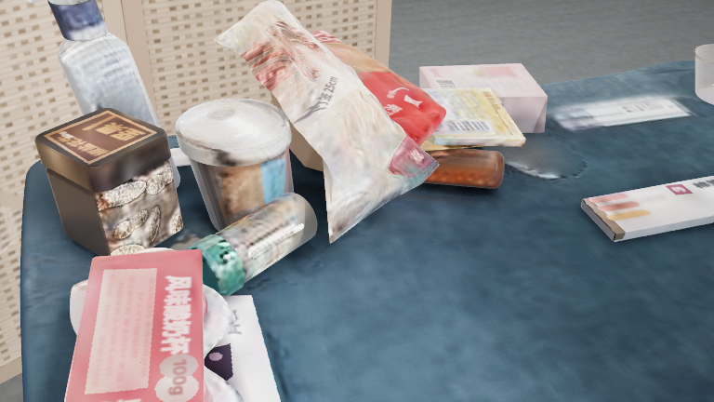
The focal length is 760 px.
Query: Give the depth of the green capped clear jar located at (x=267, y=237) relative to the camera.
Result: 49.7 cm
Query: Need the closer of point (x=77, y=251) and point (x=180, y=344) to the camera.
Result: point (x=180, y=344)
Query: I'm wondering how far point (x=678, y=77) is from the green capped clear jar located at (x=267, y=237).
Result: 52.4 cm
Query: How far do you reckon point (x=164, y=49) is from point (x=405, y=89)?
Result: 78.3 cm
